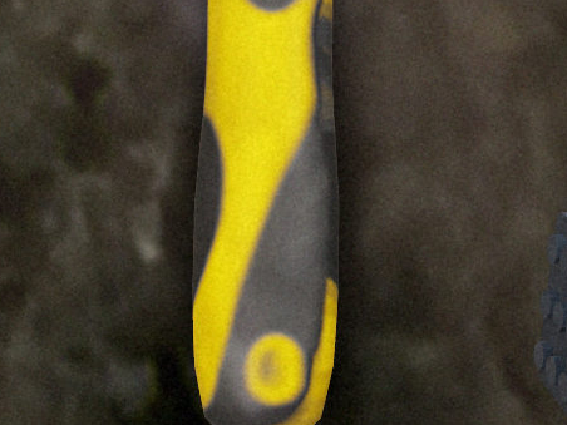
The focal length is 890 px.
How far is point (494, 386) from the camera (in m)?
0.149
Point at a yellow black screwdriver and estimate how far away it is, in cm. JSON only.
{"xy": [264, 50], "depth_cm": 12.7}
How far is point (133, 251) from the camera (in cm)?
14.8
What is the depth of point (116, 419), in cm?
14.8
